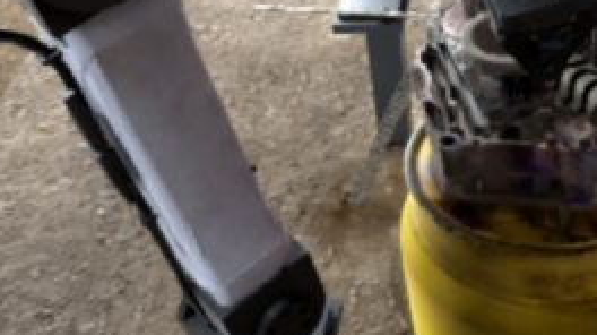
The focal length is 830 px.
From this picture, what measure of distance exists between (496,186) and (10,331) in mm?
627

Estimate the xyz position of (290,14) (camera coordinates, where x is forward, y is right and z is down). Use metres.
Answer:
(1.461, -0.014, -0.267)

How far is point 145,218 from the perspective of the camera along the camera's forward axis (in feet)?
1.400

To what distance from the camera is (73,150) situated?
1.256 meters

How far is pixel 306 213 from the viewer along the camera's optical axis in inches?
41.99

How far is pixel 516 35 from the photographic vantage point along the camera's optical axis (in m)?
0.524

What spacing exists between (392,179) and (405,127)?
3.04 inches

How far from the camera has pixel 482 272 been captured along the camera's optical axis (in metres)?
0.688

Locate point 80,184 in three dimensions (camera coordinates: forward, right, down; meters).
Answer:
(1.192, -0.313, 0.024)

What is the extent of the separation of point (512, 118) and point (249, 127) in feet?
1.881

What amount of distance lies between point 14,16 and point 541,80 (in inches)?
50.37

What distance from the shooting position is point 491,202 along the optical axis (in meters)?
0.687

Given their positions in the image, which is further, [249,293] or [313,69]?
[313,69]

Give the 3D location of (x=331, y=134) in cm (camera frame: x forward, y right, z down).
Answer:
(118.8, 4.6, -4.7)

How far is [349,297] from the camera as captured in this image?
95.7cm

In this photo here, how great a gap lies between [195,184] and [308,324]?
5.13 inches

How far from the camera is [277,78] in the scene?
1.319 meters

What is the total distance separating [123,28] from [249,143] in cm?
86.3

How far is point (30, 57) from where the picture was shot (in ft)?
4.880
